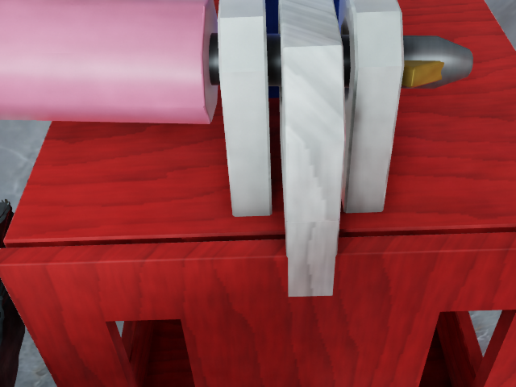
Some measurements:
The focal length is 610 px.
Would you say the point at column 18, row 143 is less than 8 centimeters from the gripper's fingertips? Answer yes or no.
No.
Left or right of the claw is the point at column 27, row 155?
Left.
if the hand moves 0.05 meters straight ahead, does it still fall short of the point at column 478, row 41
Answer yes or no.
No.
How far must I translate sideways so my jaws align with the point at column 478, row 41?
Right 28 millimeters.
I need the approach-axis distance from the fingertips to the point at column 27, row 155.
116 millimeters.
